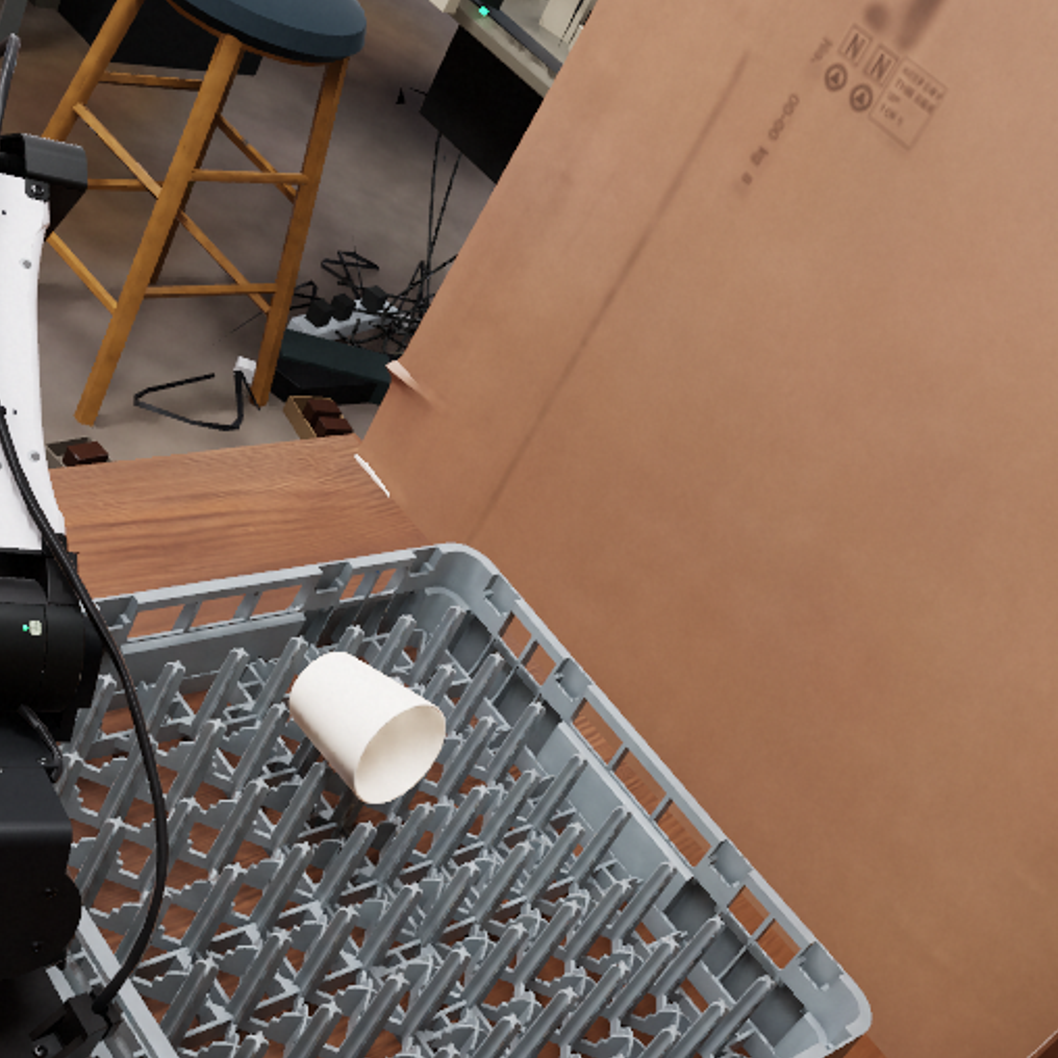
> the white cup how wide
2.7 inches
> The white cup length?
4.1 inches
> Find the depth of the white cup.
40.7 inches
